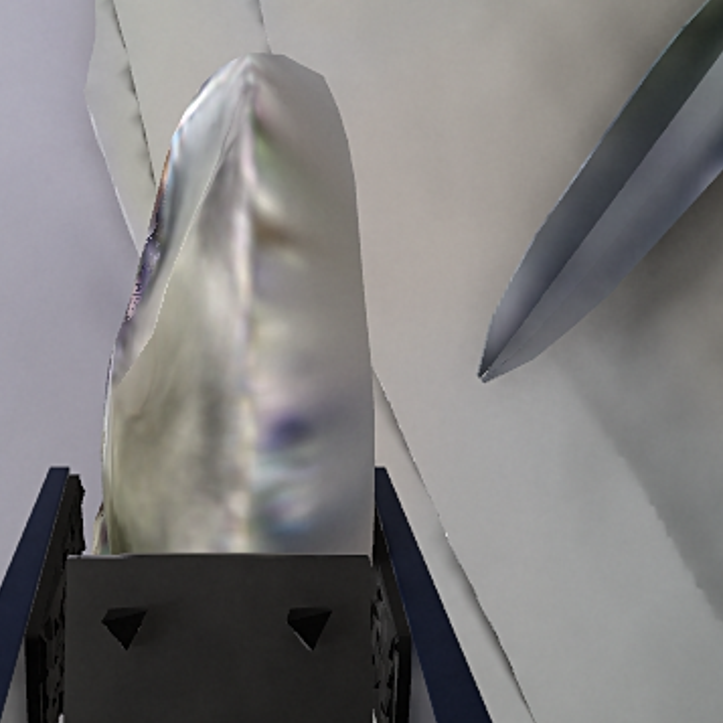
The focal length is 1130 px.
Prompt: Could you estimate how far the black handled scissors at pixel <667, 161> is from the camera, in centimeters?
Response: 30.5 cm

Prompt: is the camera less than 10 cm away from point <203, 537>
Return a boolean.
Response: false

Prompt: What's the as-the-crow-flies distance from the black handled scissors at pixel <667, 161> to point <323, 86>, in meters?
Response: 0.136 m

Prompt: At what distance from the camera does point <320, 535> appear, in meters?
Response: 0.180 m

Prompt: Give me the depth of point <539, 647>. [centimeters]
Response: 33.7 cm

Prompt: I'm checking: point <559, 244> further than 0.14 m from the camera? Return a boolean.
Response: true

